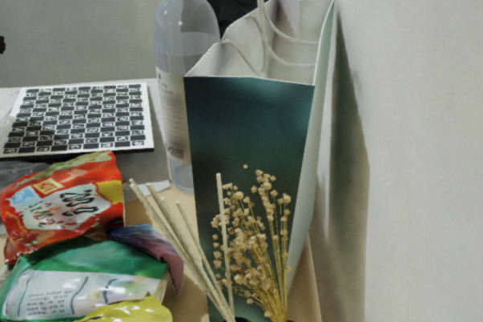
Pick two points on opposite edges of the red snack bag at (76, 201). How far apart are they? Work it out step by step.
Actual size ≈ 13.6 cm
Opposite edges: (1, 219), (122, 191)
Size in the image = √((122 - 1)² + (219 - 191)²) = 124 px
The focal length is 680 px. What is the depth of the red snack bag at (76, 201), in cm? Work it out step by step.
Depth = focal length × actual size / size in the image = 680 × 13.6 / 124 = 74.6 cm
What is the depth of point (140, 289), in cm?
64.6
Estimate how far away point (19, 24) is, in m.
2.49
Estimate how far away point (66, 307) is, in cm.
65.0
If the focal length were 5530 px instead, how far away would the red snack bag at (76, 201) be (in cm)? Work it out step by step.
Depth = focal length × actual size / size in the image = 5530 × 13.6 / 124 = 606.5 cm
